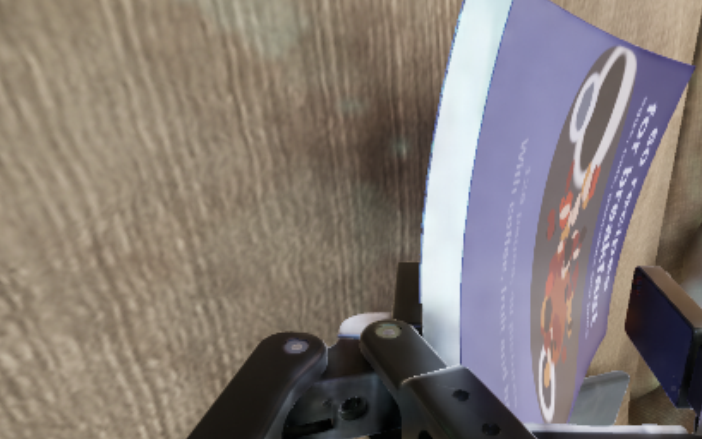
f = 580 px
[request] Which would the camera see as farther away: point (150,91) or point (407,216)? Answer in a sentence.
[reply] Point (407,216) is farther.
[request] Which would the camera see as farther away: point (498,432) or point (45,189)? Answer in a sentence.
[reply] Point (45,189) is farther.
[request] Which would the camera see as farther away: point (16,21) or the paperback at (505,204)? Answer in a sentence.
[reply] The paperback at (505,204) is farther.
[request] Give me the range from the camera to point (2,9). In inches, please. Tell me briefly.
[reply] About 4.6 inches.
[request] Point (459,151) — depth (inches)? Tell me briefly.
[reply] 4.9 inches or so.
